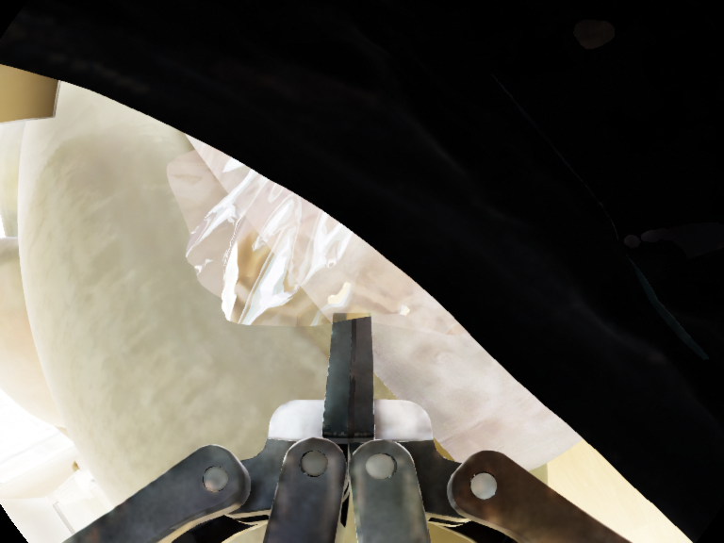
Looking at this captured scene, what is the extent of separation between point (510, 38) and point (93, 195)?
0.239 meters

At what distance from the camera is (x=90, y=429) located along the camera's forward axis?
0.095 m

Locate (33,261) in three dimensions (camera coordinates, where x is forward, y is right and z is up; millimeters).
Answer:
(111, -222, 7)

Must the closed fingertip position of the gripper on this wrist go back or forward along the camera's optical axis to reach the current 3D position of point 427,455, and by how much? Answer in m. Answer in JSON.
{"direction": "back", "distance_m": 0.038}

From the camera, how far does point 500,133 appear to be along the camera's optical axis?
0.252 ft

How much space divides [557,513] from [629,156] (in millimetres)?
105

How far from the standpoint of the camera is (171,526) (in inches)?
1.20

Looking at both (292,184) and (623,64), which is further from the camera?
(623,64)

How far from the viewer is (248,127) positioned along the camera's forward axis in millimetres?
20

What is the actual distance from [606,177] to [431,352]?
0.344 feet

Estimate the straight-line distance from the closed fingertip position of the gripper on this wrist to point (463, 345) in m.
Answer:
0.062

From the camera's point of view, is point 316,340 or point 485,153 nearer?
point 485,153

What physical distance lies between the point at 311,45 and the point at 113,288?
6.04 inches

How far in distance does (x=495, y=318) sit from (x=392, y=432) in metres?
0.047

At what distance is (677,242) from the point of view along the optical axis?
5.1cm

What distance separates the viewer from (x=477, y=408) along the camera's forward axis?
12.9cm

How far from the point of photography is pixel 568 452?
0.604 meters

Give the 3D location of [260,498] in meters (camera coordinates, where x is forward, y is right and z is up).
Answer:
(0.043, -0.019, -0.043)

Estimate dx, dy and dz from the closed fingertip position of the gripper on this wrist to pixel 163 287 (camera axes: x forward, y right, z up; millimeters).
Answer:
(47, -106, 11)

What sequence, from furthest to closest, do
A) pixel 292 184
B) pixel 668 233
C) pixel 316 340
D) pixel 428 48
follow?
pixel 316 340 > pixel 428 48 > pixel 668 233 > pixel 292 184

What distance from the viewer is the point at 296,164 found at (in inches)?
0.80

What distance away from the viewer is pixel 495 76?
0.264 feet

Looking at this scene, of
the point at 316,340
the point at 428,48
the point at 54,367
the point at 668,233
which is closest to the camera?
the point at 668,233

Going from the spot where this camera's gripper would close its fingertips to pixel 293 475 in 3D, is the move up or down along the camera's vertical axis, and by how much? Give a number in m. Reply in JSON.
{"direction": "down", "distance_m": 0.017}

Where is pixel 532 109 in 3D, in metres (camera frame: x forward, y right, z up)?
(0.080, 0.059, 0.056)

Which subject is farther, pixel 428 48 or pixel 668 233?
pixel 428 48

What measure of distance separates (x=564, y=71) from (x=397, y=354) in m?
0.148
